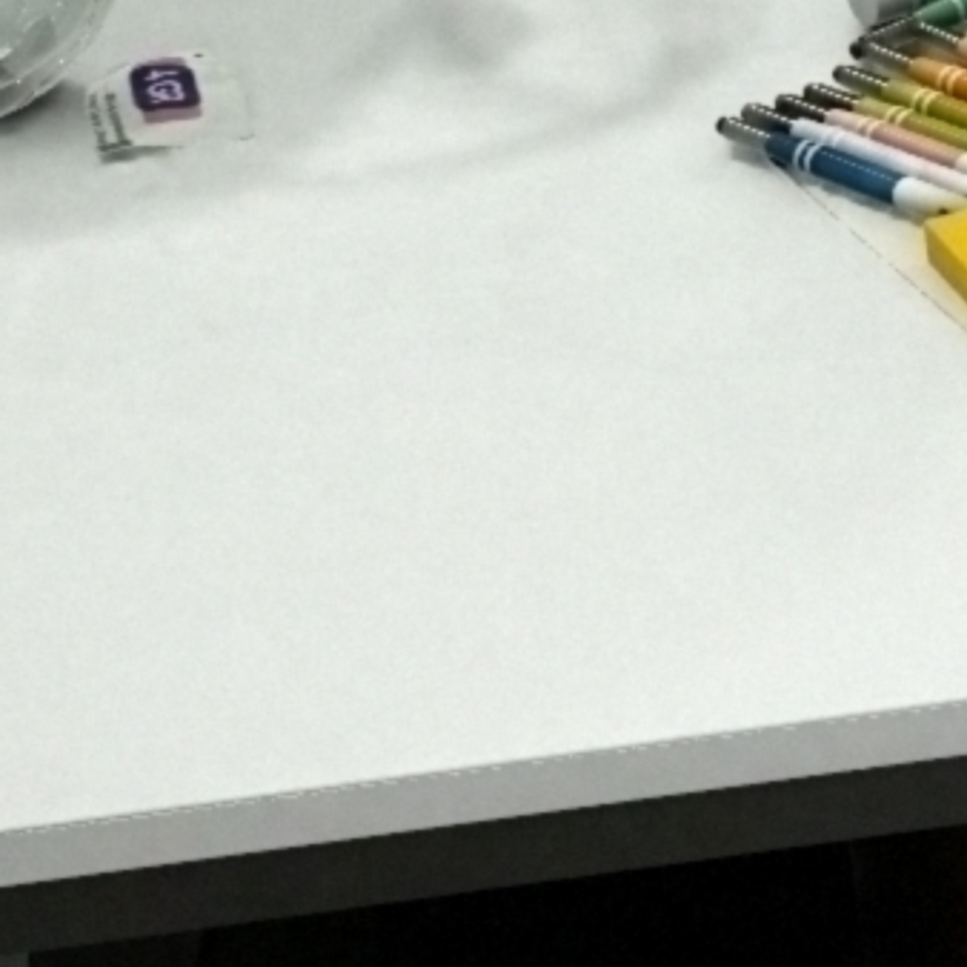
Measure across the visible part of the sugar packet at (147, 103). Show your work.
Real size: about 3.4 cm
Opposite edges: (86, 113), (242, 90)
Size in the image = sqrt((242 - 86)^2 + (113 - 90)^2) = 158 px
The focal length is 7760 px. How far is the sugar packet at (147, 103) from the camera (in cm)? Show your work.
Distance = focal length * real size / size in the image = 7760 * 3.4 / 158 = 167.0 cm
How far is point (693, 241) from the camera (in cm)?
162.0
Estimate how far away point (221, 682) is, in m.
1.471
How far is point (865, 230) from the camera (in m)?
1.615
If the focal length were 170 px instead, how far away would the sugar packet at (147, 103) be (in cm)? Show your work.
Distance = focal length * real size / size in the image = 170 * 3.4 / 158 = 3.7 cm
